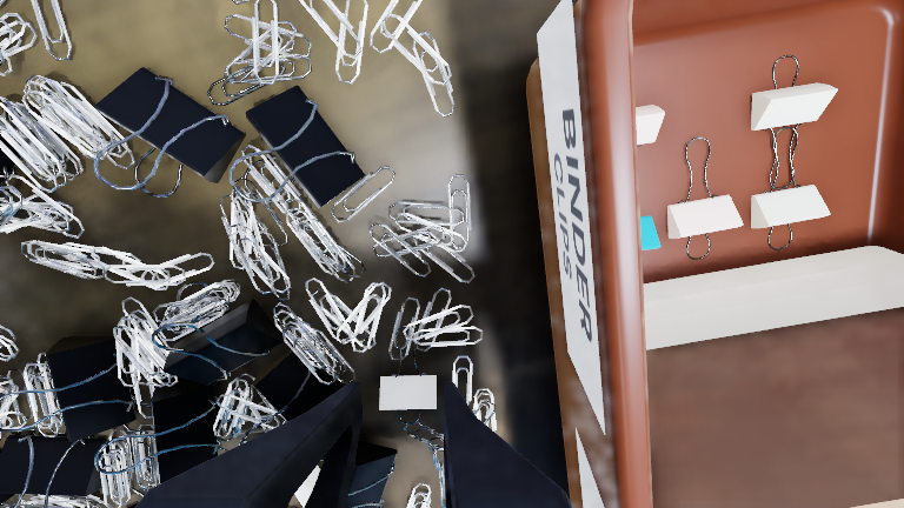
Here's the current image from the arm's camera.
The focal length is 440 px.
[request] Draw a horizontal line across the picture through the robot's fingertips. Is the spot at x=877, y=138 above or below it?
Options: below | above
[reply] above
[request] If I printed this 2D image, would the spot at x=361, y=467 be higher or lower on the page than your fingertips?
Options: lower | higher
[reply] lower
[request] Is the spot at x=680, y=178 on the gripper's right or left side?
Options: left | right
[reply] right
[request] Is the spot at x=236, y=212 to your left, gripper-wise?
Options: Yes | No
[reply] Yes
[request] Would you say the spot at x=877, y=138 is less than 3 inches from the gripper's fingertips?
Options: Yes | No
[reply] No
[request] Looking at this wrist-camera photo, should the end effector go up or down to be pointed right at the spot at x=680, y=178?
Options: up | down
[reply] up
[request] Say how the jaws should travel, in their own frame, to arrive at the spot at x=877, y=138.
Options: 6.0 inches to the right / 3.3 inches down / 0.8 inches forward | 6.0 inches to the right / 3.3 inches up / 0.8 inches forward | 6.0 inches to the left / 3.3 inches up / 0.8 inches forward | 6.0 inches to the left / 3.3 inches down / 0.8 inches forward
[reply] 6.0 inches to the right / 3.3 inches up / 0.8 inches forward
